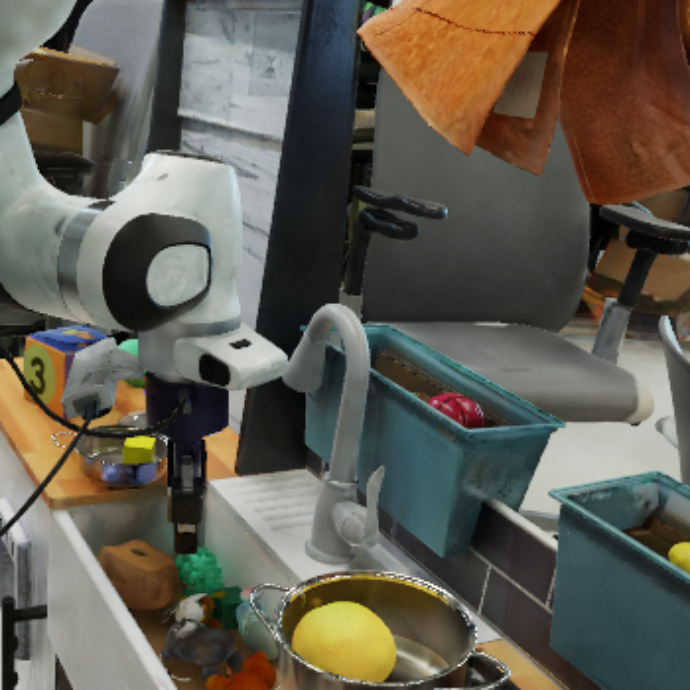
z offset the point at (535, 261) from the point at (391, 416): 1221 mm
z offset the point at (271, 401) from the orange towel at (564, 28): 372 mm
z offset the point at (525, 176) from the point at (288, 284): 1060 mm
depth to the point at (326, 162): 942 mm
